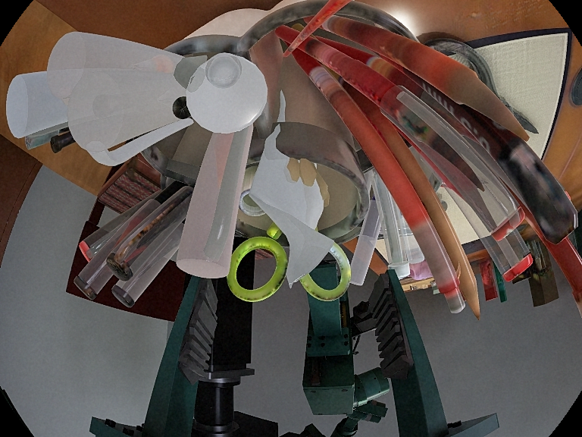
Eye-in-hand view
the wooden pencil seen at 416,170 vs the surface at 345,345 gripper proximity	The wooden pencil seen at 416,170
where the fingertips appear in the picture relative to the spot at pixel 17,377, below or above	Above
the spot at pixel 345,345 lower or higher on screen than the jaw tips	Lower
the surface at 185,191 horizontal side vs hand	Left
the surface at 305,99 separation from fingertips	8.5 cm
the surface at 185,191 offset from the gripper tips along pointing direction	1.6 cm
